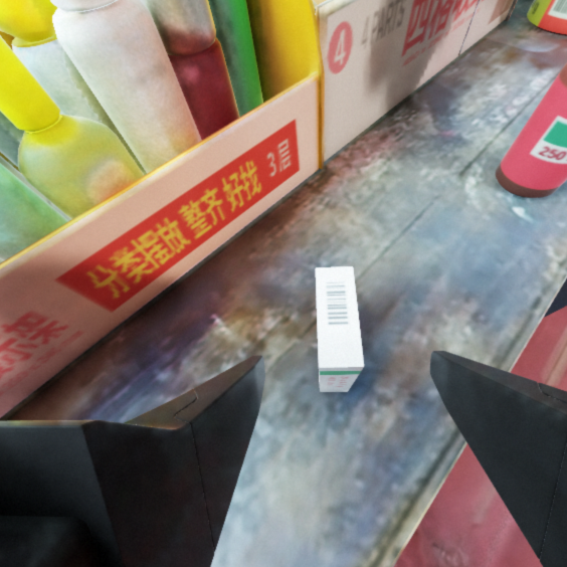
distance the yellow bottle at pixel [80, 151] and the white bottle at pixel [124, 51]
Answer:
2 inches.
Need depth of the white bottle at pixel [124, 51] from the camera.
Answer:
6 inches.
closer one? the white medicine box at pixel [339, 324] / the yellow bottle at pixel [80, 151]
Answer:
The white medicine box.
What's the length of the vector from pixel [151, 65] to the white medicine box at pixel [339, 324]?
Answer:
7 inches.
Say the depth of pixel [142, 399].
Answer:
8 inches.
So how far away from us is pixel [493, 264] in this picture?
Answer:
8 inches.
